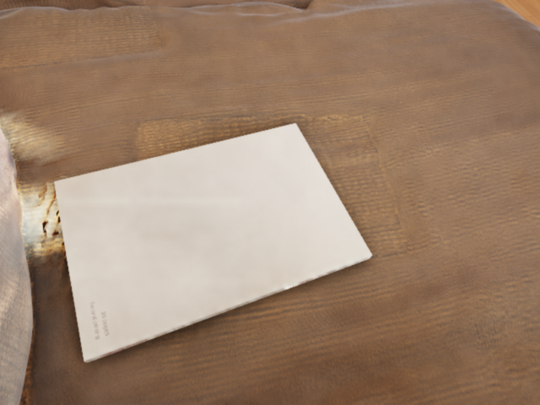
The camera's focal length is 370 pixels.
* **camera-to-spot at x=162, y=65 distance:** 0.321 metres
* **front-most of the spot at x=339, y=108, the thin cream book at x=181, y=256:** the thin cream book at x=181, y=256
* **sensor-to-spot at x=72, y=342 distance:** 0.203 metres
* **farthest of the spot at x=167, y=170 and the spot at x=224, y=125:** the spot at x=224, y=125
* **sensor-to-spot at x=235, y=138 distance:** 0.285 metres
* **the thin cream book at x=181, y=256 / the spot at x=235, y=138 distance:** 0.105 metres
